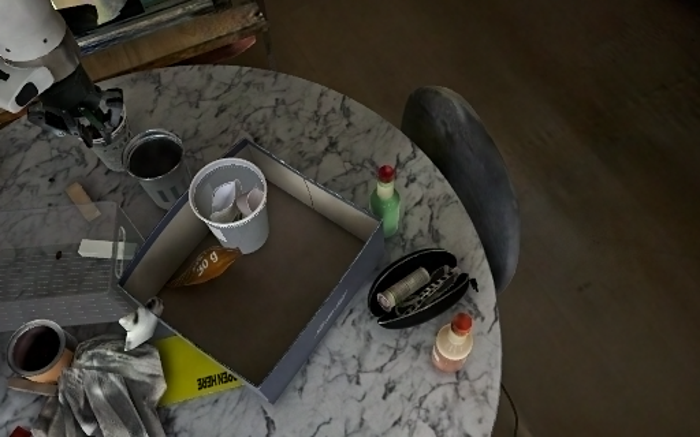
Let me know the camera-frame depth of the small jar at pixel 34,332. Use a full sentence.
The small jar at pixel 34,332 has a depth from the camera of 96.6cm.
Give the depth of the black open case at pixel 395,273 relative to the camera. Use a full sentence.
The camera depth at the black open case at pixel 395,273 is 99.7cm.
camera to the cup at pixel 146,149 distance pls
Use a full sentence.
The cup at pixel 146,149 has a depth from the camera of 104.4cm.
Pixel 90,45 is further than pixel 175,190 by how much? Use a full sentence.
With pixel 175,190 set to zero depth, pixel 90,45 sits at 25.0cm.
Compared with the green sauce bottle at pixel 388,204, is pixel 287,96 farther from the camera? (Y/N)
Y.
